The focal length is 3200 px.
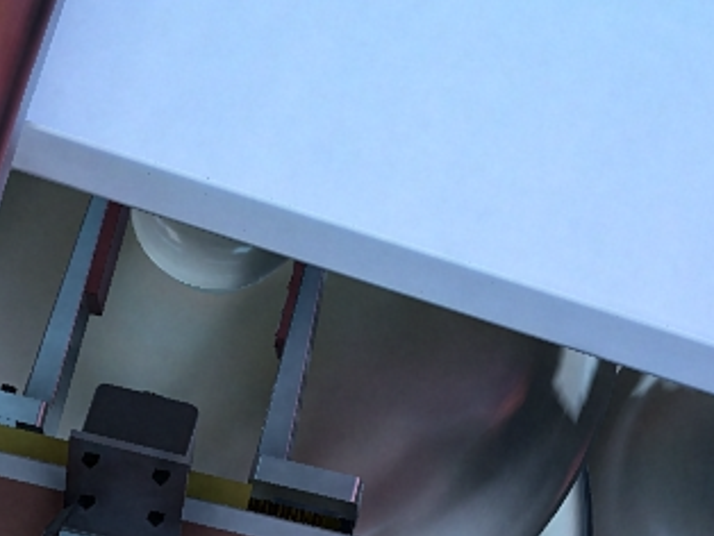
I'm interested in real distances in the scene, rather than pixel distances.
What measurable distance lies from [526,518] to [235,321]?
9.2 centimetres

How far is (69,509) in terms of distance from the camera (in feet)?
2.373

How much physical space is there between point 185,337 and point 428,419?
0.063 meters

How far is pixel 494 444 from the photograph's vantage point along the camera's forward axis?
791mm

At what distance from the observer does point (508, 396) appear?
31.27 inches

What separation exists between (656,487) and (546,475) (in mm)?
45

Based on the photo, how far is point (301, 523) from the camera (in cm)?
73.4

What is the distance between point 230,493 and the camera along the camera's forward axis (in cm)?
74.0

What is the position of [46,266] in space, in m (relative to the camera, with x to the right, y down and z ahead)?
(-0.077, 0.000, 0.792)

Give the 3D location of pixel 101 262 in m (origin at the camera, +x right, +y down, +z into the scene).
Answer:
(-0.061, -0.001, 0.761)

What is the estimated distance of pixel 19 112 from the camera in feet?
2.193

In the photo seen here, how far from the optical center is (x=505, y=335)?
79.8cm

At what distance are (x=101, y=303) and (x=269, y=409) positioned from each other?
52 mm

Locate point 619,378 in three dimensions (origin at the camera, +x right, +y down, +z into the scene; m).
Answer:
(0.072, 0.030, 0.877)

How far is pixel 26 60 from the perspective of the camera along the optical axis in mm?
668

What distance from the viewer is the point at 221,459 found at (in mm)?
779
